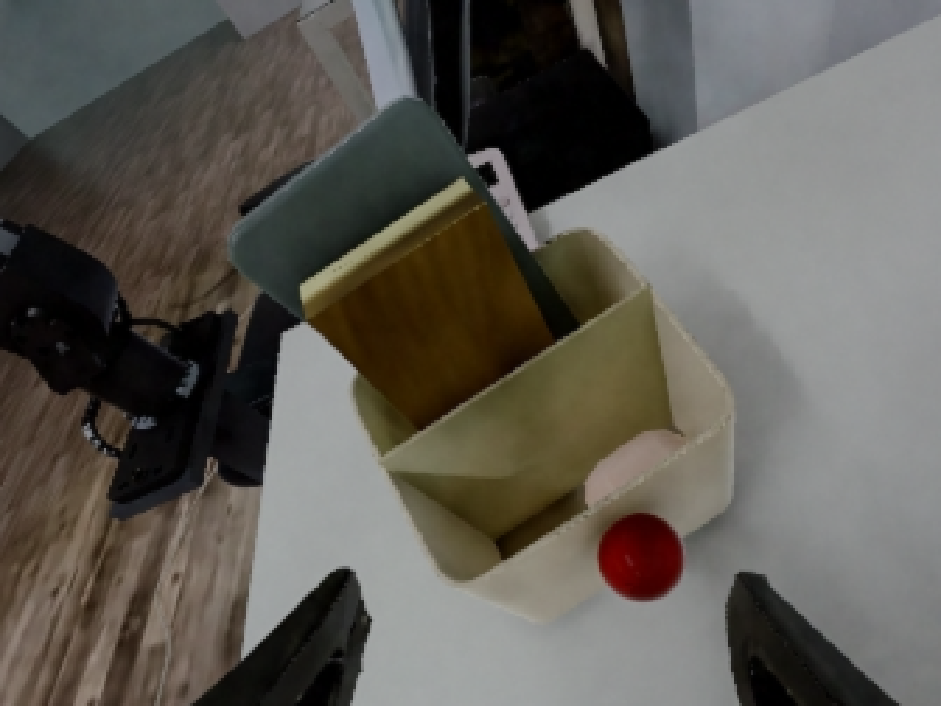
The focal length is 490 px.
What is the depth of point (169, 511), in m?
1.602
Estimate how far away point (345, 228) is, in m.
0.161
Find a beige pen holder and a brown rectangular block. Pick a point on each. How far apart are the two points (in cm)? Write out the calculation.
Beige pen holder: at (477, 525), depth ~ 23.9 cm
Brown rectangular block: at (463, 334), depth ~ 16.8 cm
Gap in the image plane ~ 8.2 cm
Depth gap = 23.9 - 16.8 = 7.1 cm
Straight-line distance = sqrt(gap in the image plane**2 + depth gap**2) = sqrt(8.2**2 + 7.1**2) = 10.8 cm
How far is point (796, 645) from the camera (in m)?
0.074
